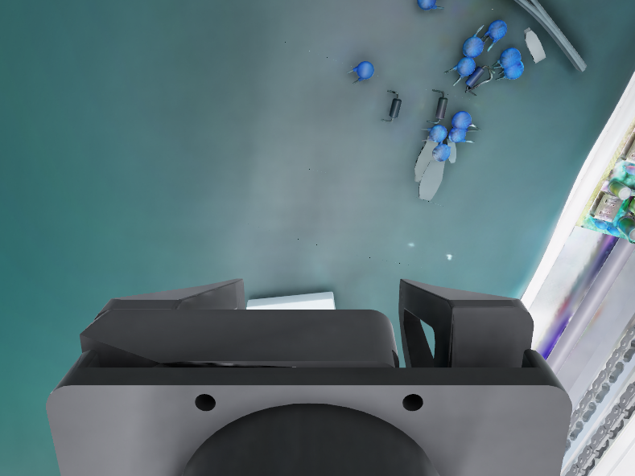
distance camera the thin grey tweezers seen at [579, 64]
It's about 22.3 cm away.

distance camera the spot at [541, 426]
Maybe 10.8 cm.

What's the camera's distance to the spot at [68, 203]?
Close to 26.7 cm.

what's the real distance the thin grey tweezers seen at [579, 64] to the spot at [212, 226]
17.8 cm

